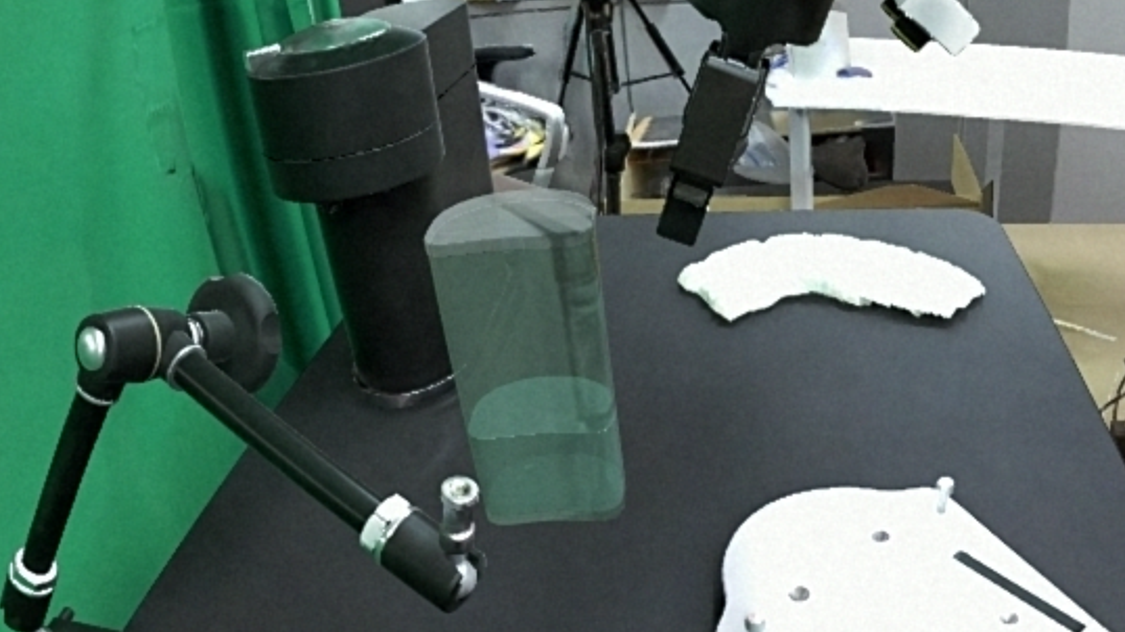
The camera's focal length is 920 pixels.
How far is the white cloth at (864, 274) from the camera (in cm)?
89.8
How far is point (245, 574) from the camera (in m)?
0.58
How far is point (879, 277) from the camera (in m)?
0.86
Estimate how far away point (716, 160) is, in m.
0.43
